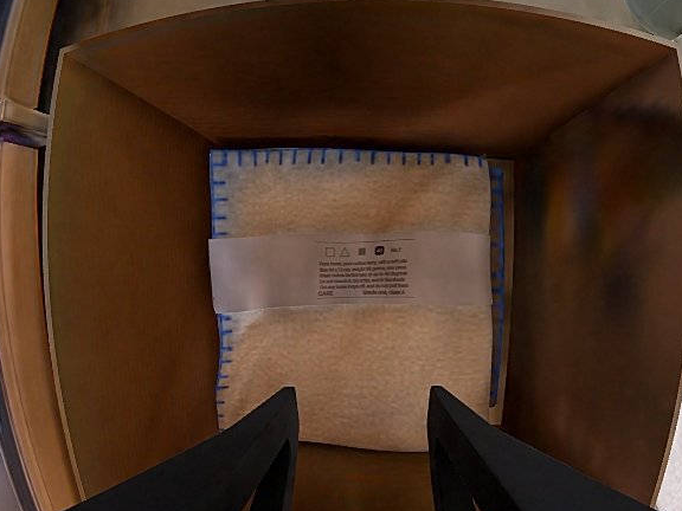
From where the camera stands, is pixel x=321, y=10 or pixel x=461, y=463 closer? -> Pixel x=461, y=463.
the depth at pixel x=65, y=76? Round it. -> 5 inches.
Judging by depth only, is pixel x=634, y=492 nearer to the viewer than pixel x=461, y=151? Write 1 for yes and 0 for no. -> 1
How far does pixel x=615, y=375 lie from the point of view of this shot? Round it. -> 5 inches.
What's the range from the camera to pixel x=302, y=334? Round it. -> 10 inches.
